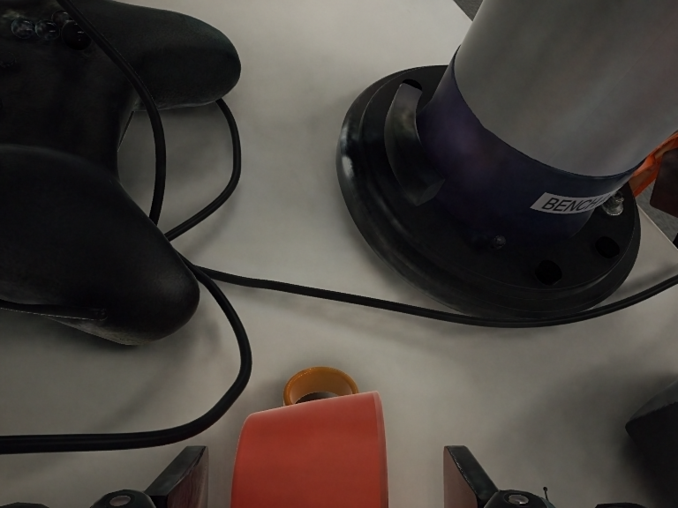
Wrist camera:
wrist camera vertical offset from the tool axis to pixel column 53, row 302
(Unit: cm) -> up by 5.1
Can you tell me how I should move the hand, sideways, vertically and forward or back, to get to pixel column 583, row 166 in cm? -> right by 9.6 / up by 10.1 / forward by 3.2
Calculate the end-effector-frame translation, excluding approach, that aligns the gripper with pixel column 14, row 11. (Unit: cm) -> left by 12.3 / up by 16.4
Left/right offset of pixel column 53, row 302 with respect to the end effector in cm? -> left by 8.9
